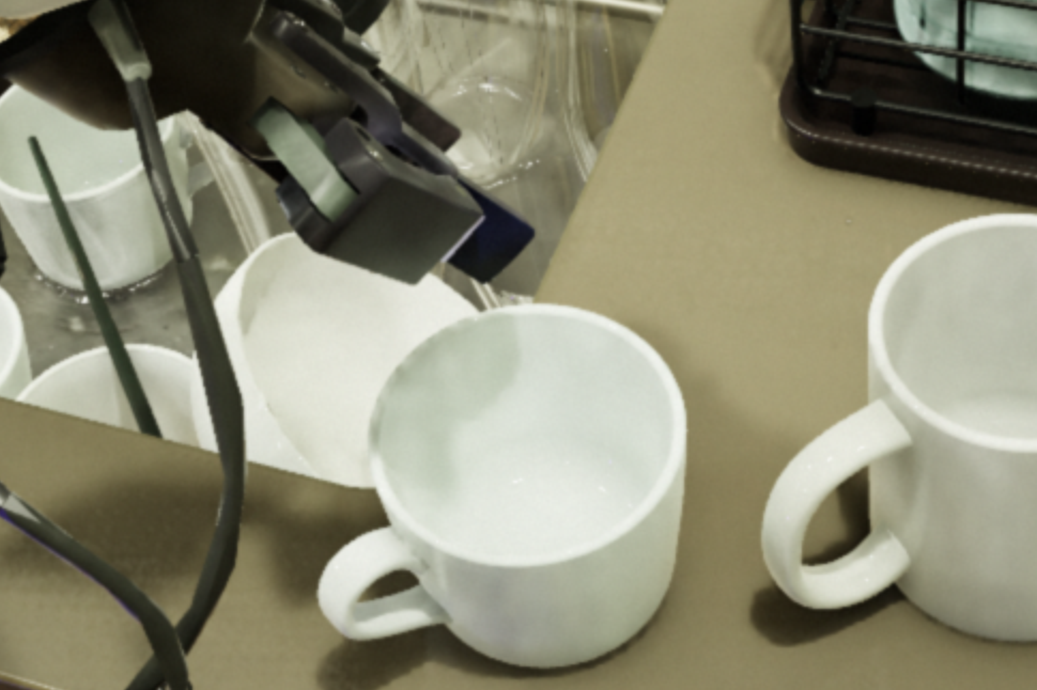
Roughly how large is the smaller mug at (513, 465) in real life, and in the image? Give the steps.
True size ~ 10.1 cm
Endpoints: (484, 653), (539, 303)
Apparent size = sqrt((539 - 484)**2 + (653 - 303)**2) = 354 px
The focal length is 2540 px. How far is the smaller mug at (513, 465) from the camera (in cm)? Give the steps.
Distance from the camera = focal length * true size / apparent size = 2540 * 10.1 / 354 = 72.5 cm
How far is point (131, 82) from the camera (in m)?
0.56
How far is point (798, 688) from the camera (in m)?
0.72
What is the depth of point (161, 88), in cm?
59.6
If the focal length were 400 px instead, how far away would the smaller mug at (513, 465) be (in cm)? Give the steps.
Distance from the camera = focal length * true size / apparent size = 400 * 10.1 / 354 = 11.4 cm
